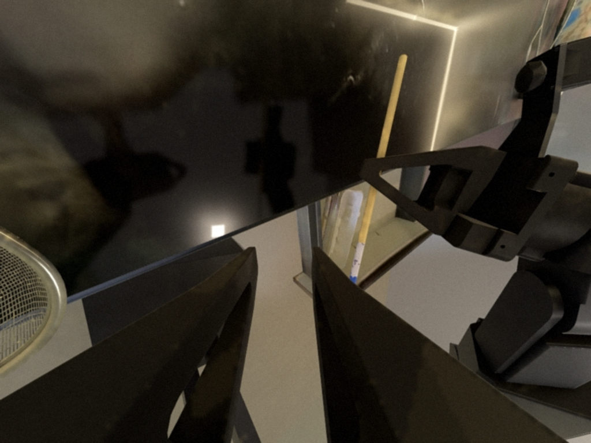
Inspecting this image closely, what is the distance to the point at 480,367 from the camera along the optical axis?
0.804 ft

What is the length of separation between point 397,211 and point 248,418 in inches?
34.81

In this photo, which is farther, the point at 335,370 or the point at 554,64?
the point at 554,64

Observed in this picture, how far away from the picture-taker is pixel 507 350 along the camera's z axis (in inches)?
8.21

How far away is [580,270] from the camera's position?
0.132 m

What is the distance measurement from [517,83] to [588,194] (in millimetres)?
87

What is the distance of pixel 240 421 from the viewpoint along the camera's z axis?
56.3cm

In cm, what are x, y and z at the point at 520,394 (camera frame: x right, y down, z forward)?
(24.5, 18.9, 22.1)

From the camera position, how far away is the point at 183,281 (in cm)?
82.1

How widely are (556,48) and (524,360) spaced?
0.258 metres

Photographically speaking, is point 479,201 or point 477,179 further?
point 479,201

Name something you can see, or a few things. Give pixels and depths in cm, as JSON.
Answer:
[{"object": "metal mesh basket", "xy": [53, 279], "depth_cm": 10.2}]

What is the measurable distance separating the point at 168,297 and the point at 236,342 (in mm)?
921

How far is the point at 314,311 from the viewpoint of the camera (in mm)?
81

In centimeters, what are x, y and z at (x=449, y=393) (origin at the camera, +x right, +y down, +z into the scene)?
(1.9, 2.1, 2.5)

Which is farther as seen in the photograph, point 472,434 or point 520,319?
point 520,319

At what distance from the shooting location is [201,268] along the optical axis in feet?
2.777

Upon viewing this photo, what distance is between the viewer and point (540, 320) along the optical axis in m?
0.167
